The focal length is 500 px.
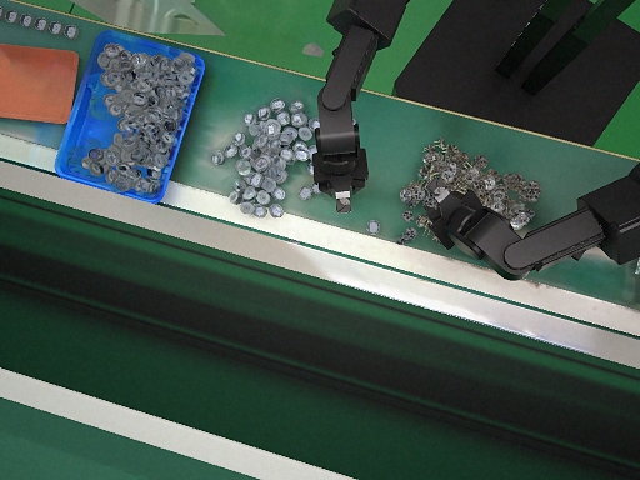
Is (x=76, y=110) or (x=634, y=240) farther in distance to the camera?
(x=76, y=110)

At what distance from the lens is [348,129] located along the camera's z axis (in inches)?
32.91

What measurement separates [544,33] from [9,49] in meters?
1.25

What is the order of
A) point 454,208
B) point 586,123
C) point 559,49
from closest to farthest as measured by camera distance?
point 454,208 < point 559,49 < point 586,123

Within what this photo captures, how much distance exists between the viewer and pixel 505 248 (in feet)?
2.61

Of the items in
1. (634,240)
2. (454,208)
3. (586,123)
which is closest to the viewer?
(634,240)

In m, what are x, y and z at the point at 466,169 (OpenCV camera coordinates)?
(0.303, -0.146, 1.031)

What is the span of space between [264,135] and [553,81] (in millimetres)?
993

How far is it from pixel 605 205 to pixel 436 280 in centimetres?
35.9

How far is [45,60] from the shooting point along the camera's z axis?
109.7cm

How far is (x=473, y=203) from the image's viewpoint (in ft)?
2.95

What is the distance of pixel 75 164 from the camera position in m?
1.08

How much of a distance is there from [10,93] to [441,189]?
0.95m

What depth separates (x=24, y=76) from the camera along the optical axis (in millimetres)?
1098

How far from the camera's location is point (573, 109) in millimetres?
1517

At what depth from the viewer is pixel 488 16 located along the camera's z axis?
5.077 ft

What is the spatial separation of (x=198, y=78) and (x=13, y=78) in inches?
16.68

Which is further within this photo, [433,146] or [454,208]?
[433,146]

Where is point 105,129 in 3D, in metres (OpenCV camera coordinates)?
(-0.463, -0.239, 1.080)

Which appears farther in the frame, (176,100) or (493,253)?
(176,100)

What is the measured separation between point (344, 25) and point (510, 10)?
3.065 ft

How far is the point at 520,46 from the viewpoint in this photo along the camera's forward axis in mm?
1349

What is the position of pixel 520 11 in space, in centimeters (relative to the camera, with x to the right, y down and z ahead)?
(61.9, -70.4, 154.3)
